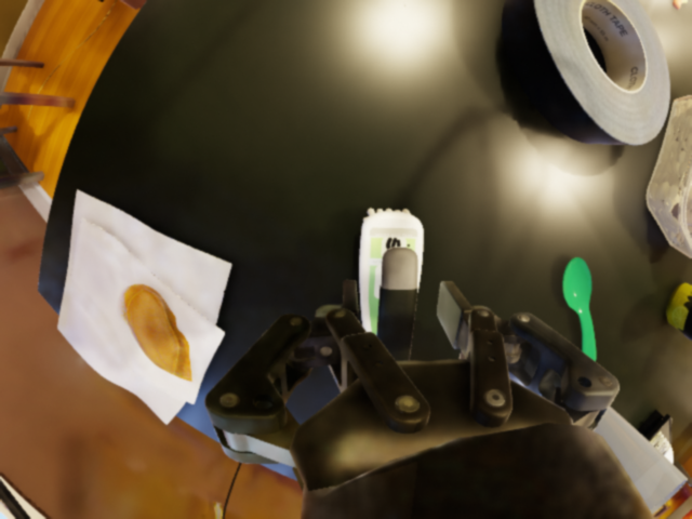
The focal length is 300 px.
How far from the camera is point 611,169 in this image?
0.611ft

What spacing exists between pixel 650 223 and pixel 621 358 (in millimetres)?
169

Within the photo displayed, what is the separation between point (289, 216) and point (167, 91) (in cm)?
14.1

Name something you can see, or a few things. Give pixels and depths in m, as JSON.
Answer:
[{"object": "napkins", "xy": [175, 268], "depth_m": 0.212}, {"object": "green plastic spoon", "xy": [574, 279], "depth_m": 0.215}, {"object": "brown food", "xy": [167, 353], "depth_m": 0.231}, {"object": "grey tape roll", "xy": [615, 115], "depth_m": 0.129}]

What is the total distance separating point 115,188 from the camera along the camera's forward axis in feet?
0.655

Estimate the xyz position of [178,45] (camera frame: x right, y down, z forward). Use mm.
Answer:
(-127, -163, 166)

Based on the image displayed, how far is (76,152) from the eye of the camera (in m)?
0.188

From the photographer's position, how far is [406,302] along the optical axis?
0.503 feet

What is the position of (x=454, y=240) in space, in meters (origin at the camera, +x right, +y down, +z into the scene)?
(0.079, -0.014, 0.210)

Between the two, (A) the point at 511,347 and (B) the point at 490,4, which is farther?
(B) the point at 490,4

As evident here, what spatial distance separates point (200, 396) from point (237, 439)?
24.0cm

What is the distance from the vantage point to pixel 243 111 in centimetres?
18.4

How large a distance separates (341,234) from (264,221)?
0.181 ft

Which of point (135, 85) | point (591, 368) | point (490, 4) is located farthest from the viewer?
point (135, 85)

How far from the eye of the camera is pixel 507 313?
0.747 feet

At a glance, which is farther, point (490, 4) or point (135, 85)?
point (135, 85)

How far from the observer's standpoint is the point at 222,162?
195mm

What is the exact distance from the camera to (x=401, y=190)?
0.200m
